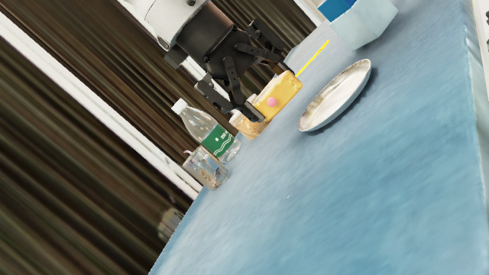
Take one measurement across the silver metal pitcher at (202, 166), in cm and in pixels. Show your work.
True span ~ 5.4 cm
Opposite edges: (194, 176), (213, 155)
Span in the image = sqrt((213 - 194)**2 + (176 - 155)**2) = 28 px
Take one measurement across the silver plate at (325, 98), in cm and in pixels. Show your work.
True span ~ 13.5 cm
Opposite edges: (302, 131), (370, 62)
Span in the image = sqrt((370 - 302)**2 + (131 - 62)**2) = 97 px
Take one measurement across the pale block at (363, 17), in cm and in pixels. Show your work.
True span ~ 6.6 cm
Opposite edges: (353, 5), (379, 36)
Span in the image = sqrt((379 - 353)**2 + (36 - 5)**2) = 40 px
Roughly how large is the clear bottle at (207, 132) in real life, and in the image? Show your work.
True span ~ 14.8 cm
Opposite edges: (183, 110), (234, 155)
Span in the image = sqrt((234 - 183)**2 + (155 - 110)**2) = 68 px
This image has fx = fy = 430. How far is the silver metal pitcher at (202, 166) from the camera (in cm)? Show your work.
Depth = focal length * true span / span in the image = 430 * 5.4 / 28 = 82.9 cm
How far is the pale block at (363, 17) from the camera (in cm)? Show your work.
Depth = focal length * true span / span in the image = 430 * 6.6 / 40 = 71.0 cm
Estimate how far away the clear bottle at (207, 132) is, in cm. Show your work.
Depth = focal length * true span / span in the image = 430 * 14.8 / 68 = 93.6 cm
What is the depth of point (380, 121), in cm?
45.0
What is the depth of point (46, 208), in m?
0.79
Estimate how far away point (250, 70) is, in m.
1.46
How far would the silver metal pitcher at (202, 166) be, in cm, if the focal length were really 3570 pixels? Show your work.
Depth = focal length * true span / span in the image = 3570 * 5.4 / 28 = 688.5 cm
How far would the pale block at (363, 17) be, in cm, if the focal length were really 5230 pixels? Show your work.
Depth = focal length * true span / span in the image = 5230 * 6.6 / 40 = 863.0 cm
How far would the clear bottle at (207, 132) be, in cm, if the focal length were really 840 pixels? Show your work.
Depth = focal length * true span / span in the image = 840 * 14.8 / 68 = 182.8 cm
